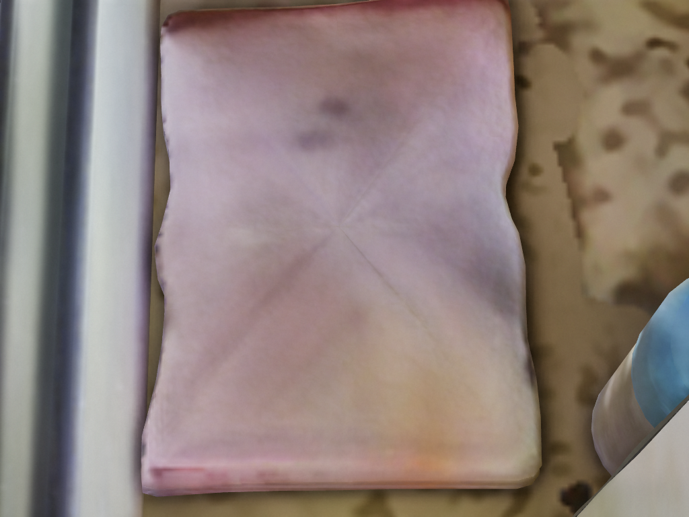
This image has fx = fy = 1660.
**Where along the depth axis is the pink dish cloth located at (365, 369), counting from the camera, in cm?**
34.9 centimetres.

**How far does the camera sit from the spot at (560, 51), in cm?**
38.6 centimetres.

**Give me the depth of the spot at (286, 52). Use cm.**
37.3 centimetres.

